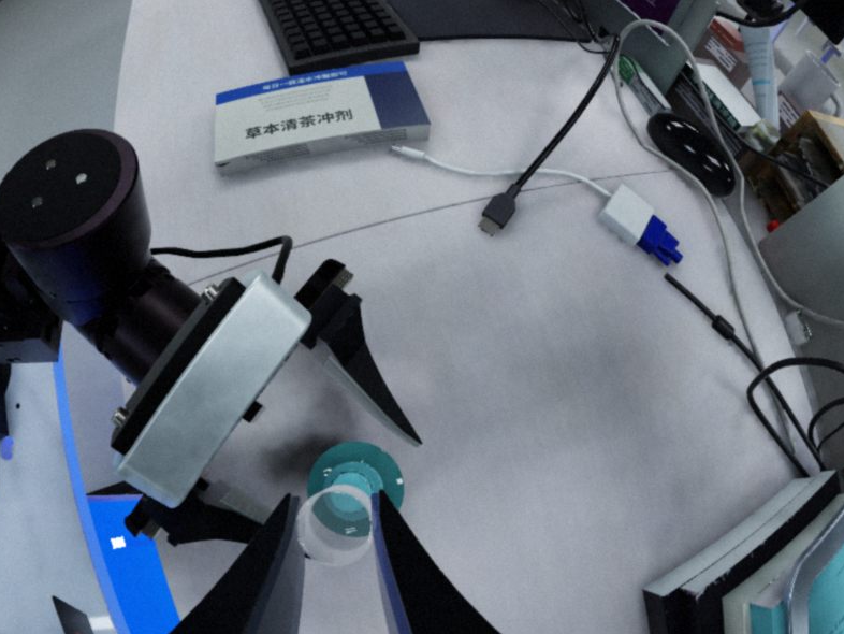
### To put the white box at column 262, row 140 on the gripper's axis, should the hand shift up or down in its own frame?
Move up.

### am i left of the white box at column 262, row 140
No

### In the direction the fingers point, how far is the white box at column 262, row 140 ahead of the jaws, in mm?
About 290mm, forward only.

